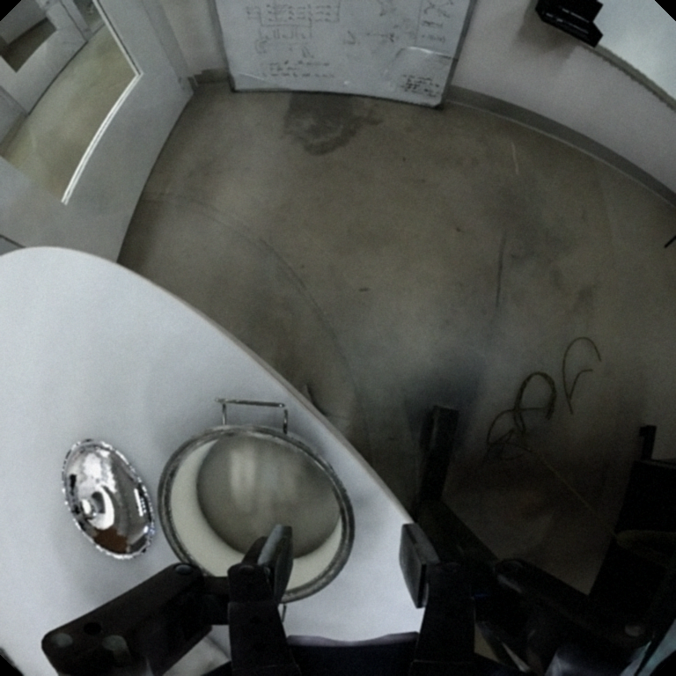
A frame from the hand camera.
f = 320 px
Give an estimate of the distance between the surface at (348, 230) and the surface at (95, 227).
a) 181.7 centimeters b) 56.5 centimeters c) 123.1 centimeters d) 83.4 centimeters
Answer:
d) 83.4 centimeters
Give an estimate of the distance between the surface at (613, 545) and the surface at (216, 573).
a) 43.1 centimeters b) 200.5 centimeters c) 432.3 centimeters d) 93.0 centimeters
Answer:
d) 93.0 centimeters
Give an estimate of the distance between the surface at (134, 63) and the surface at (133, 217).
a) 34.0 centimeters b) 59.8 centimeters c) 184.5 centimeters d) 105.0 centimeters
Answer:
b) 59.8 centimeters
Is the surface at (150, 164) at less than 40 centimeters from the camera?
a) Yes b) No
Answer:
b) No
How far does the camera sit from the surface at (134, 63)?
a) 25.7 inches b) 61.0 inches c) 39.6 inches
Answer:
a) 25.7 inches
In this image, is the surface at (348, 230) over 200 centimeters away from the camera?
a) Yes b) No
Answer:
b) No
